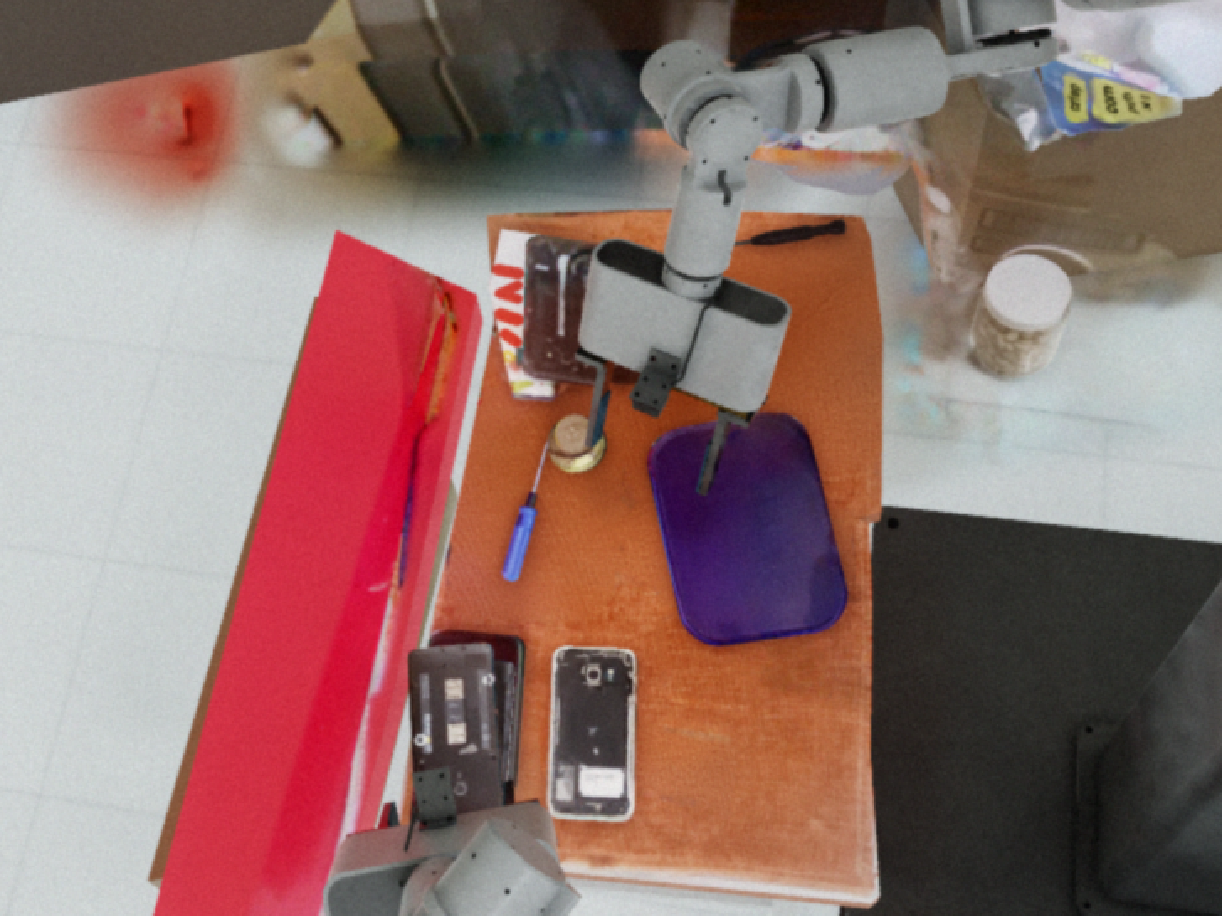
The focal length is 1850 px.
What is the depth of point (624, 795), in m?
1.501
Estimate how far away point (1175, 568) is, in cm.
179.9
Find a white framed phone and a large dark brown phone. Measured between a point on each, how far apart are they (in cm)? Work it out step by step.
White framed phone: pixel (587, 740), depth ~ 152.7 cm
Large dark brown phone: pixel (553, 301), depth ~ 171.4 cm
Offset across the image ~ 35.8 cm
Depth offset = 171.4 - 152.7 = 18.7 cm
Total distance = sqrt(offset across the image**2 + depth offset**2) = sqrt(35.8**2 + 18.7**2) = 40.4 cm
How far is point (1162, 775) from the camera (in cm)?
143.5
